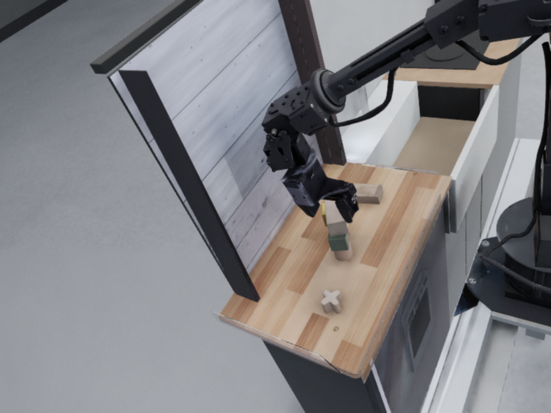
distance from camera to the green block at 339,246: 0.691 m
distance from camera to the surface at 503,127: 1.217 m
distance from camera to the surface at 463,211: 0.874 m
